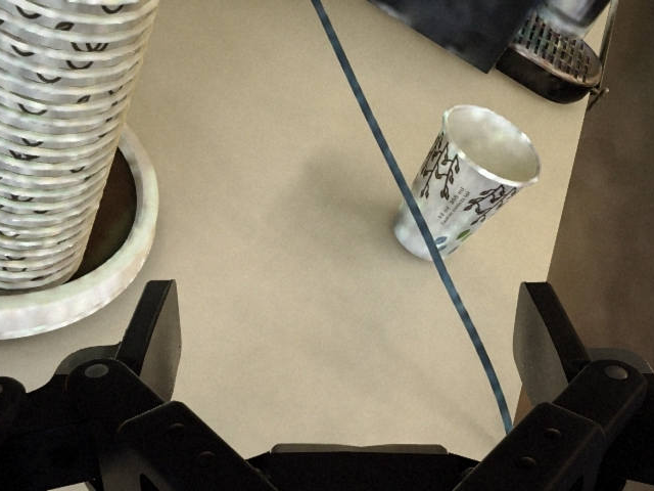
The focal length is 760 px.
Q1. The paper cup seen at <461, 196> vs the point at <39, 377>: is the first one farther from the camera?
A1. yes

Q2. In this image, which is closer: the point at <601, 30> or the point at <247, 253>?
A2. the point at <247, 253>

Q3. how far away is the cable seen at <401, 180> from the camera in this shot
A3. around 0.523 meters

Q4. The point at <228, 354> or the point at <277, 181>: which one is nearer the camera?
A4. the point at <228, 354>

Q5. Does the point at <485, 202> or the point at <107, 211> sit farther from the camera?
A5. the point at <485, 202>

